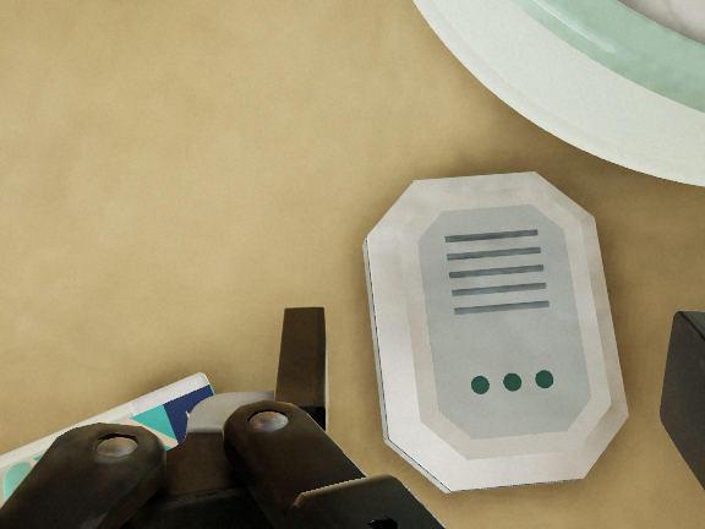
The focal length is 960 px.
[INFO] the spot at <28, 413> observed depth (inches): 7.5
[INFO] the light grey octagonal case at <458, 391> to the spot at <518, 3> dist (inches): 2.7
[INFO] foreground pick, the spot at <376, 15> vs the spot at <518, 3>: spot at <518, 3>
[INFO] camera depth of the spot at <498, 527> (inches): 7.6
